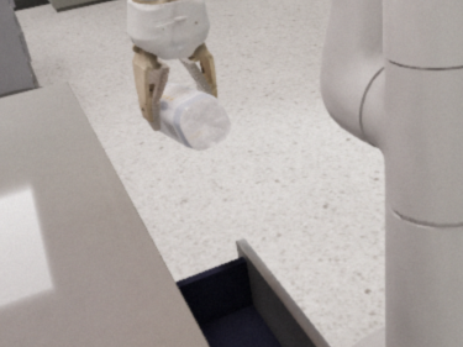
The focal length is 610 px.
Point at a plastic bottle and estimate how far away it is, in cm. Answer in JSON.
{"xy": [195, 112], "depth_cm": 68.9}
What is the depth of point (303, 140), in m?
2.441
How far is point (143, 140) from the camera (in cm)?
261.8
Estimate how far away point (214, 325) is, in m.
1.076
